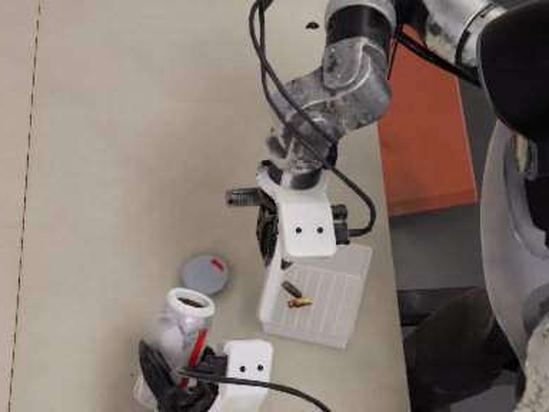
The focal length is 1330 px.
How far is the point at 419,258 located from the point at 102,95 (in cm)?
93.9

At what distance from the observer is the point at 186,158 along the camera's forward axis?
149.6 cm

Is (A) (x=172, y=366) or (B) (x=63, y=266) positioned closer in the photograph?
(A) (x=172, y=366)

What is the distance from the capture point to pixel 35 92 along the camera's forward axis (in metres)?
1.557

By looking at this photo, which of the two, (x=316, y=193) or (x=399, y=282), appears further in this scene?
(x=399, y=282)

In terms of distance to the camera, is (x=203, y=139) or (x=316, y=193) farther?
(x=203, y=139)

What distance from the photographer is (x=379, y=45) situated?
118.5 centimetres

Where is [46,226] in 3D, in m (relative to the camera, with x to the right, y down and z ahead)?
(-0.248, 0.023, 1.444)

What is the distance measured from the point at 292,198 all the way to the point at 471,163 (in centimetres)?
129.9

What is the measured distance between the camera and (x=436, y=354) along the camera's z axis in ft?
5.050

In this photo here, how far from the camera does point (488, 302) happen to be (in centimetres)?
149.1

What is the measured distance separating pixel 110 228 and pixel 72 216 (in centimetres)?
4.6

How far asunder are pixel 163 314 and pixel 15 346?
0.213 metres

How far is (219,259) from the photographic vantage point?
4.607 ft

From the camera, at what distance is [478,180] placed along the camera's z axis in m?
2.440

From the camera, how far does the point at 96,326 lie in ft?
4.491

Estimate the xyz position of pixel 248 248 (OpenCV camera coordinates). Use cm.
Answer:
(-2.8, 4.5, 142.3)
